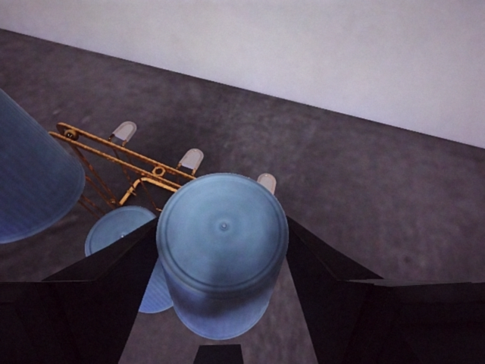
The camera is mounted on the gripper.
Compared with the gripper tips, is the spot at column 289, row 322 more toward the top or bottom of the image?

Bottom.

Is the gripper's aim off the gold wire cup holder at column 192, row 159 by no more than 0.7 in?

No.

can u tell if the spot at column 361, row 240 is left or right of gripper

Right.

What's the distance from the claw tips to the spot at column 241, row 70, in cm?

Roughly 43.7 cm.

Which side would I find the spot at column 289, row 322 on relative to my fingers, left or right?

Right.

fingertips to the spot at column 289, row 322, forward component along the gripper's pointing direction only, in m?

Roughly 0.083 m.

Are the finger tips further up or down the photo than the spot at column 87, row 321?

Up.

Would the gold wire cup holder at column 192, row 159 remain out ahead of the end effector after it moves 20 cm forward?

No.

